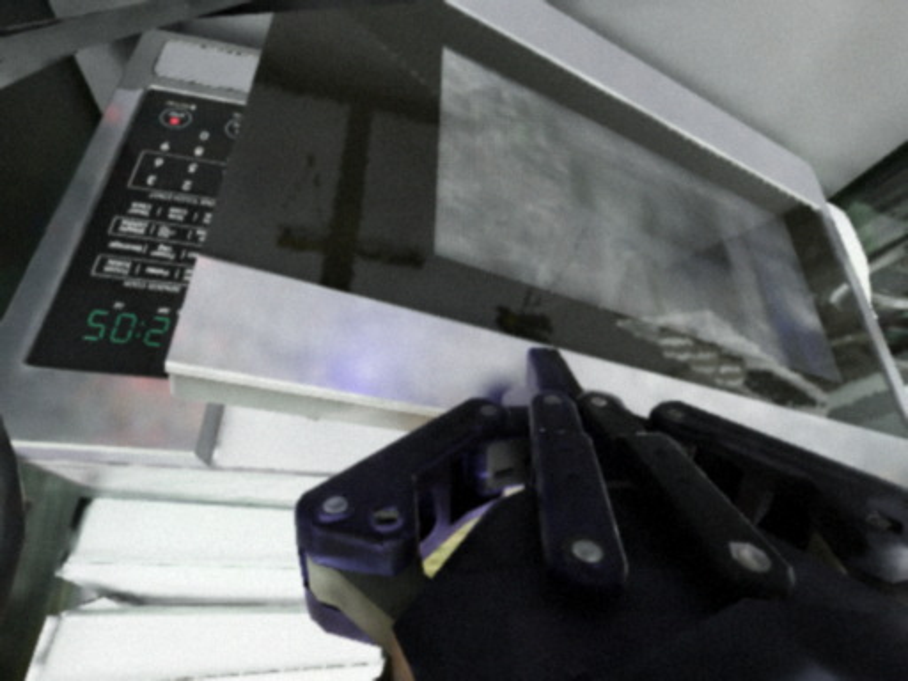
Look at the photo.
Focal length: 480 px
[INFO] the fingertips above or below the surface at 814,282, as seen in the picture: below
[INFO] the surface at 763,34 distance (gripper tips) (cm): 35.5
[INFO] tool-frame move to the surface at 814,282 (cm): 23.3 right / 1.4 down / 18.1 forward
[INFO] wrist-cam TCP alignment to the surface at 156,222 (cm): 19.7 left / 3.8 up
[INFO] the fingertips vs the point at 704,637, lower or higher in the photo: higher
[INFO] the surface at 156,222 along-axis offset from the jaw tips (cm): 12.1
